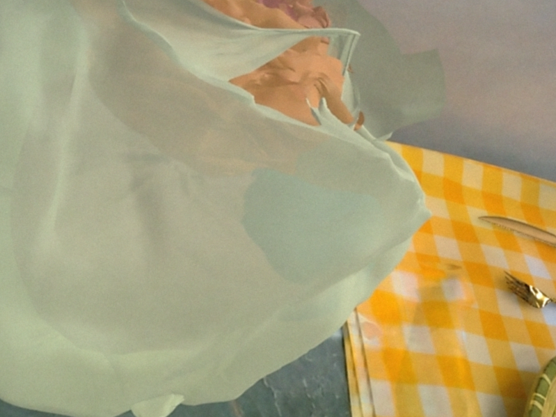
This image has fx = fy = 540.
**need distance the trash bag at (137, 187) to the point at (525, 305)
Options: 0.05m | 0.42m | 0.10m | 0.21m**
0.42m

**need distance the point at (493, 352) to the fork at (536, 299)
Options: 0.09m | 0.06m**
0.09m

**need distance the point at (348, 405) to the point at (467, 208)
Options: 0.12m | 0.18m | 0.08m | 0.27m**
0.27m

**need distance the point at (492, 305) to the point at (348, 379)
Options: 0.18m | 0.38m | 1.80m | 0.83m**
0.18m

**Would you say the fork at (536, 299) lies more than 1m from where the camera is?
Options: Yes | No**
No

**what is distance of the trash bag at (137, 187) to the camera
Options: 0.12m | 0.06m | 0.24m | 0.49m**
0.24m

